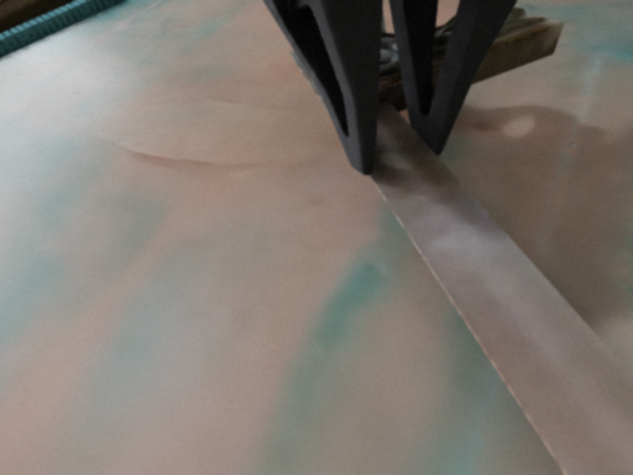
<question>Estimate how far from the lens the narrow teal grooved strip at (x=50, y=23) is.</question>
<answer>The depth is 441 mm.</answer>
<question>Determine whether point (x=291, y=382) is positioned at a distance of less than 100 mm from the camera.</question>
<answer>Nope</answer>
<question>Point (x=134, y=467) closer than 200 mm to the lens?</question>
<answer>Yep</answer>
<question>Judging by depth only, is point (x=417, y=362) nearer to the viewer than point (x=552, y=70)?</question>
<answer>Yep</answer>
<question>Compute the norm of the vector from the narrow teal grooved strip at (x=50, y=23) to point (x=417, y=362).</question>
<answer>My estimate is 571 mm.</answer>
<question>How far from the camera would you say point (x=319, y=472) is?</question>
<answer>It's 124 mm away.</answer>
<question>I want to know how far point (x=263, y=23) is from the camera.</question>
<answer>Approximately 366 mm.</answer>
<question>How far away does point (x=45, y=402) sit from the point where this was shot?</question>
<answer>151 mm or so.</answer>
